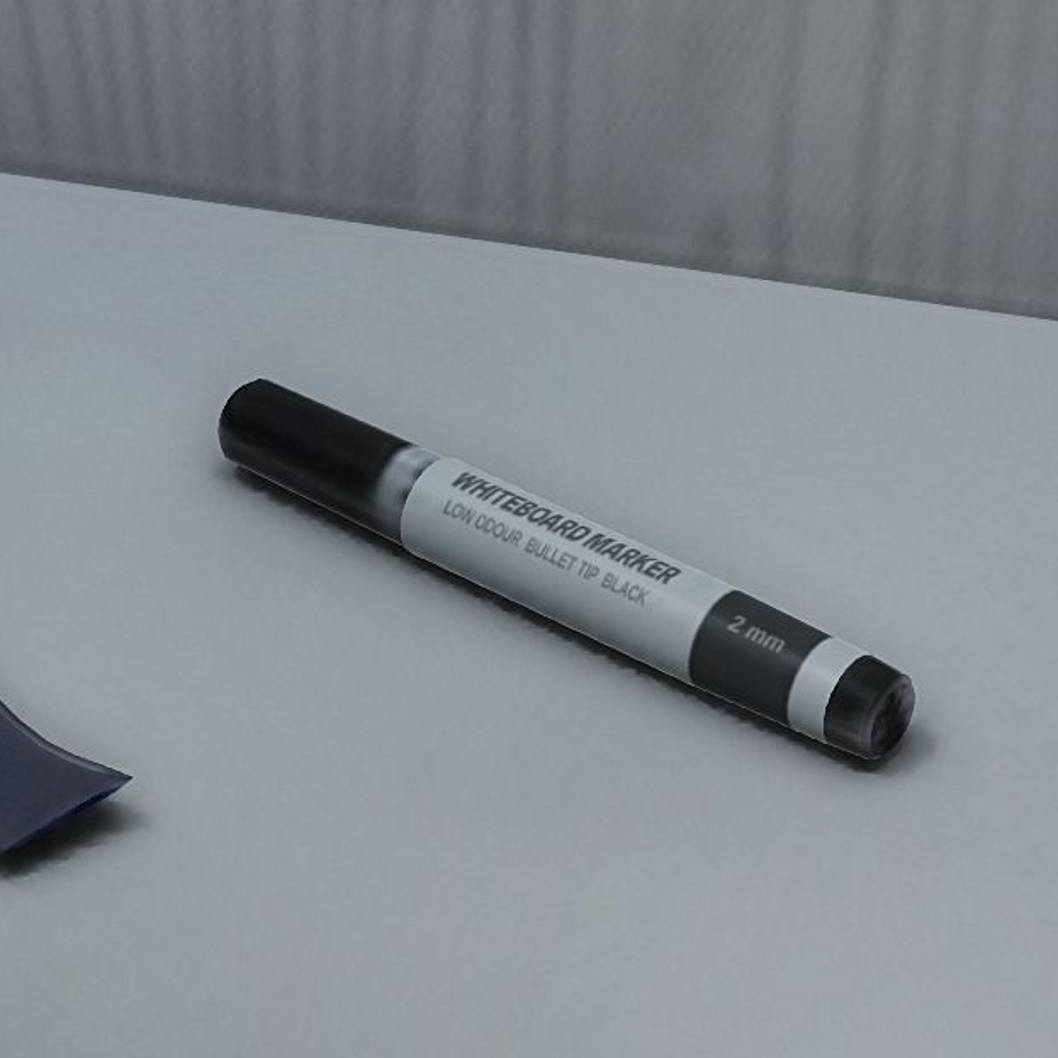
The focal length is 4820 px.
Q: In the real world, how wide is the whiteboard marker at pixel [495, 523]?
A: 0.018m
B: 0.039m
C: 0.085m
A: A
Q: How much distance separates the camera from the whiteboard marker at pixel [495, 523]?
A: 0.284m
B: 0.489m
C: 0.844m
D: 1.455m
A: C
